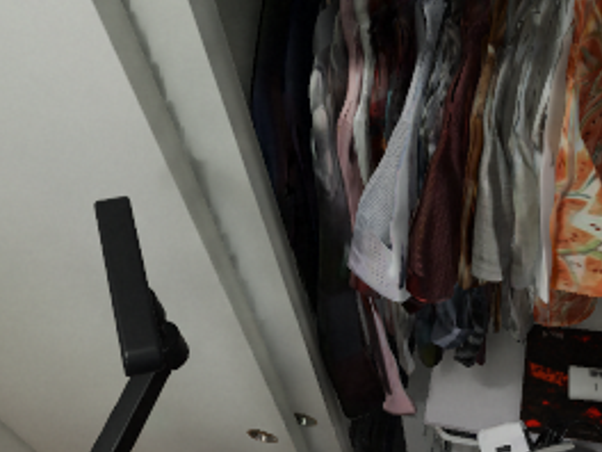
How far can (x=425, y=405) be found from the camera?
4.892 feet

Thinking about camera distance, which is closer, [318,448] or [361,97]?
[361,97]

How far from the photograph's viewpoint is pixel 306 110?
1073 mm

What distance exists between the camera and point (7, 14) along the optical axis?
2.314 feet

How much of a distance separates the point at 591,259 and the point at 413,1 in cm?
37.1

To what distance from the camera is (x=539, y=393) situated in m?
1.465

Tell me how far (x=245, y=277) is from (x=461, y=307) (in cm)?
32.5

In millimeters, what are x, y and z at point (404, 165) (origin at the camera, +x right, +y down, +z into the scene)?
(118, -69, 952)

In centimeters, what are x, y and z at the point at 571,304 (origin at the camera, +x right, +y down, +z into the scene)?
(43.3, 12.6, 135.3)

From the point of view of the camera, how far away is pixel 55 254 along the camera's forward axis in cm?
107.0

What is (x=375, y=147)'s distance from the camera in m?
0.980

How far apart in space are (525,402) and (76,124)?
975mm

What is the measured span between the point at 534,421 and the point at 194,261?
2.453 feet

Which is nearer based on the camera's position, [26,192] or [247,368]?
[26,192]

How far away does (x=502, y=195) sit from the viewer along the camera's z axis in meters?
0.951

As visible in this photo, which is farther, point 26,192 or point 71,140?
point 26,192

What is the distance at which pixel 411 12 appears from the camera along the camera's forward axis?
0.934 meters
